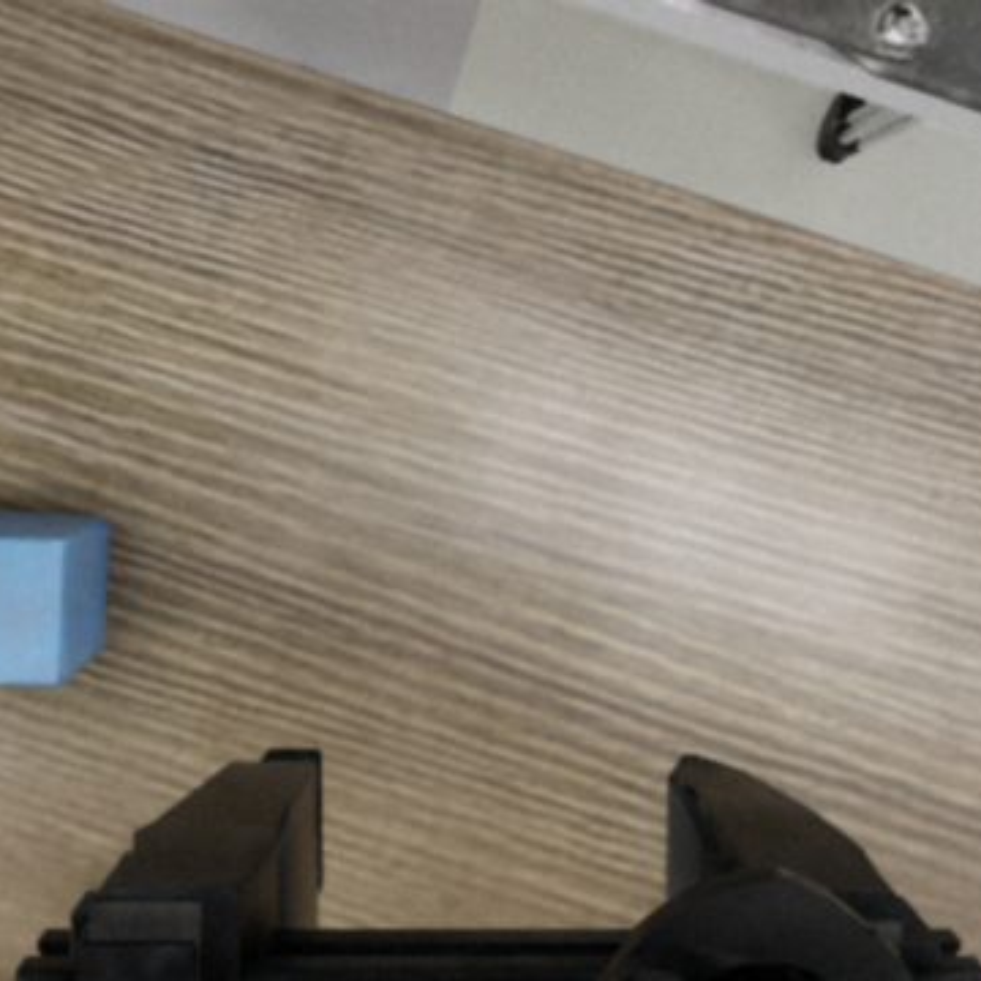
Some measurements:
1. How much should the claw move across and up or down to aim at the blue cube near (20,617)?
To face the blue cube near (20,617) head-on, the hand should translate 91 millimeters left and 18 millimeters up.
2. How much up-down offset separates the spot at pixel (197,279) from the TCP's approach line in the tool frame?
Looking through the wrist camera, the vertical separation between the gripper's forward line and the spot at pixel (197,279) is 86 millimeters up.
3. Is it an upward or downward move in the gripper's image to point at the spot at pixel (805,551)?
To point straight at the spot at pixel (805,551), the robot's hand shifts in its camera picture up.
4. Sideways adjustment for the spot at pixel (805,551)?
The horizontal offset in the image from the tool tip to the spot at pixel (805,551) is 71 millimeters right.
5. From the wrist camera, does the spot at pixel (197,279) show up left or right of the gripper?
For alignment with the spot at pixel (197,279), the direction of travel is left.
